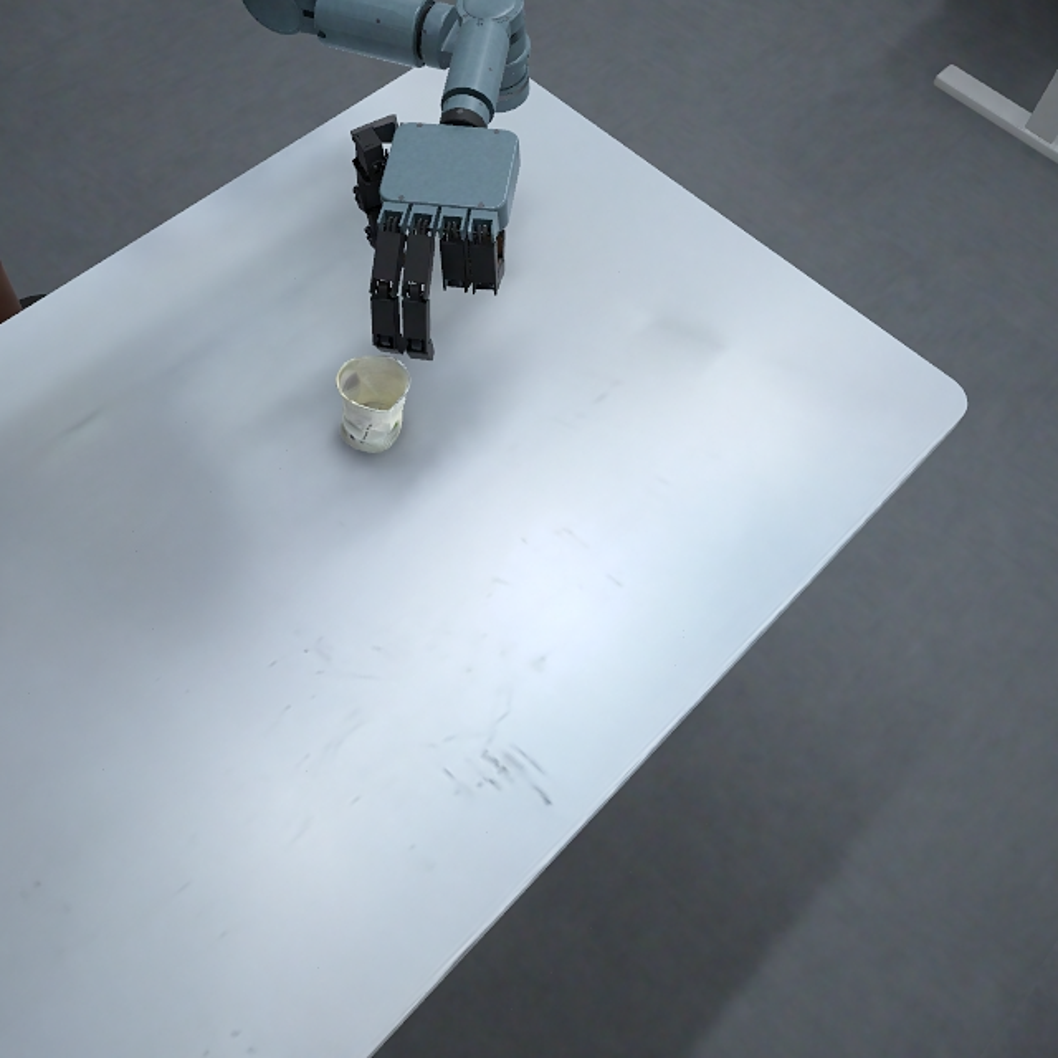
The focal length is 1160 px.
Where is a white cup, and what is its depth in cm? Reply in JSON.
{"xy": [379, 404], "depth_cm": 114.2}
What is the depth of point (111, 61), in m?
2.406
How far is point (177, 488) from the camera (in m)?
1.083
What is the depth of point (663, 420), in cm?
116.8
